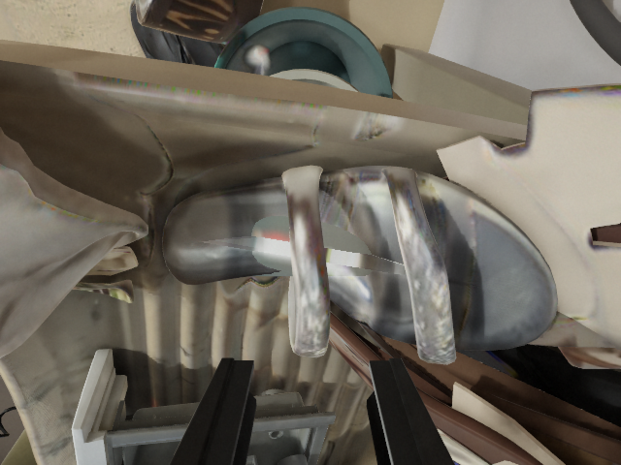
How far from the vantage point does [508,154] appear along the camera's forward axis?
0.15 meters

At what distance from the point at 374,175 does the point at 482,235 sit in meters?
0.06

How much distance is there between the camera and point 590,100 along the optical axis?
0.13 m

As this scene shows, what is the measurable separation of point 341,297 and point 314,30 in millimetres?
751

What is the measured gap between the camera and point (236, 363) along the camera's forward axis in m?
0.13

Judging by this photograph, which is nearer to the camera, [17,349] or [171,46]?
[17,349]

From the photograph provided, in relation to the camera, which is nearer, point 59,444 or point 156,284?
point 156,284

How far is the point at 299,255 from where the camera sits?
0.16 m

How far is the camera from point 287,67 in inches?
37.59

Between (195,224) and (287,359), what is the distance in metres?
0.17

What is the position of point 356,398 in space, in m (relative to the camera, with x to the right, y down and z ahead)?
(0.052, 0.189, 0.398)

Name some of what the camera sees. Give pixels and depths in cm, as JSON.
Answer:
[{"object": "silver sandal", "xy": [345, 232], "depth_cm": 19.3}]

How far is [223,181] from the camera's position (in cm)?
22.1

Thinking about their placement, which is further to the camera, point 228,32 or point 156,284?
point 228,32

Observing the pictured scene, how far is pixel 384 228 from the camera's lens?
0.18m

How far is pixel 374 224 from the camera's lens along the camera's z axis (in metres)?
0.18

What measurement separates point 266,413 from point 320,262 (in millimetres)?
204

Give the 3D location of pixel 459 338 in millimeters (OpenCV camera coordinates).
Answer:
(78, 56, 184)
